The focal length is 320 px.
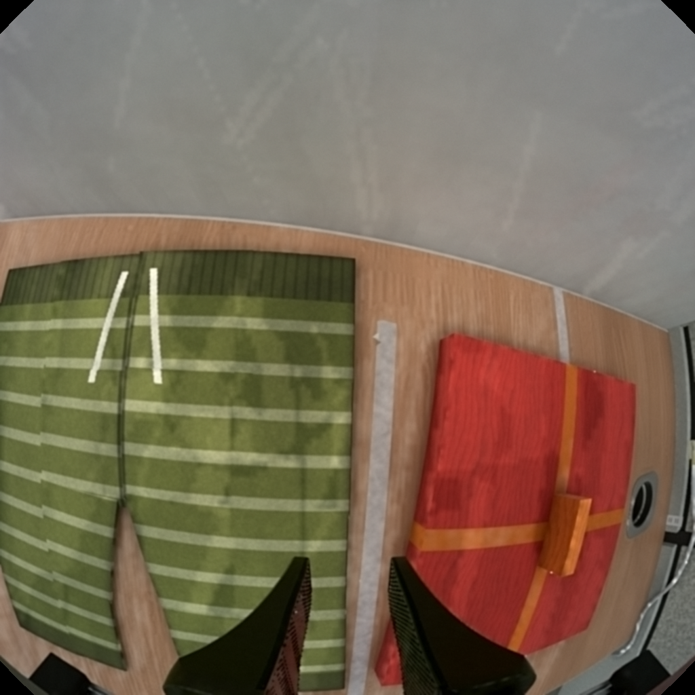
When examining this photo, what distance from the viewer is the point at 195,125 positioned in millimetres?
115

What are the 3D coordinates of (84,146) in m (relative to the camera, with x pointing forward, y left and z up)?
(0.112, 0.147, 0.113)

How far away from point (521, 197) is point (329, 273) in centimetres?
12.4

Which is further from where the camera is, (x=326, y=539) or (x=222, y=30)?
(x=326, y=539)

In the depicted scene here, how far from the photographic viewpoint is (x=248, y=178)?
0.157 m

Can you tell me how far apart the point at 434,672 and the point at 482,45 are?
179 mm

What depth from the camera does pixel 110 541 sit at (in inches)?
5.34

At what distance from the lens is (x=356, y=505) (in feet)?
0.577

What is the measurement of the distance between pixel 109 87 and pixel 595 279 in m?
0.350

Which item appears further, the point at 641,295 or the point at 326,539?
the point at 641,295

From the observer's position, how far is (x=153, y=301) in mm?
171

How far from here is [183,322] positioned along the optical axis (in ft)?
0.567

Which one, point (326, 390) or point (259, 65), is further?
point (326, 390)

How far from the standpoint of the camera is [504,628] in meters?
0.153

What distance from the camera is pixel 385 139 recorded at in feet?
0.413

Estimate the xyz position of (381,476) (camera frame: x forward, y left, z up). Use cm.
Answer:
(18.2, -2.0, -7.7)

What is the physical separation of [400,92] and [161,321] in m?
0.172
